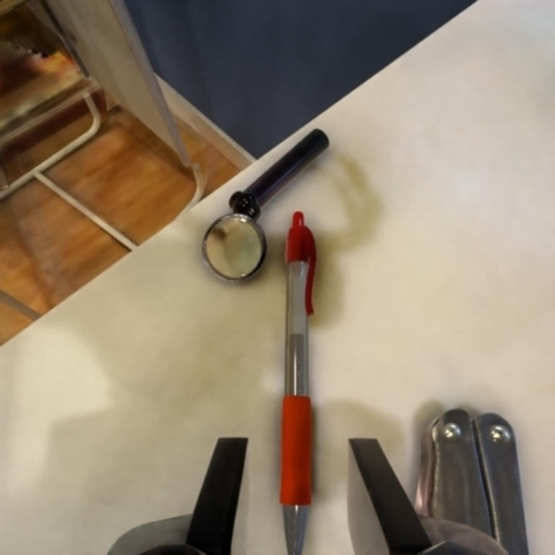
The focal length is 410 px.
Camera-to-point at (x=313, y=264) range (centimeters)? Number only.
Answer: 18.2
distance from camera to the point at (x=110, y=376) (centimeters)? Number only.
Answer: 17.3
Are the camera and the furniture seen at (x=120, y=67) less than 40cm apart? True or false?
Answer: false
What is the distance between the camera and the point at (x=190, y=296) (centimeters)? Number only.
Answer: 18.8
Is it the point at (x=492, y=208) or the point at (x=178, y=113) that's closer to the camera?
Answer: point at (x=492, y=208)
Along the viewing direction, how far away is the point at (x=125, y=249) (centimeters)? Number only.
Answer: 101.6
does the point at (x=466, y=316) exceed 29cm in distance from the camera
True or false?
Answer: false
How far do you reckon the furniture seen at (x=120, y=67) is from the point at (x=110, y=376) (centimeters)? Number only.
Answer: 83.9
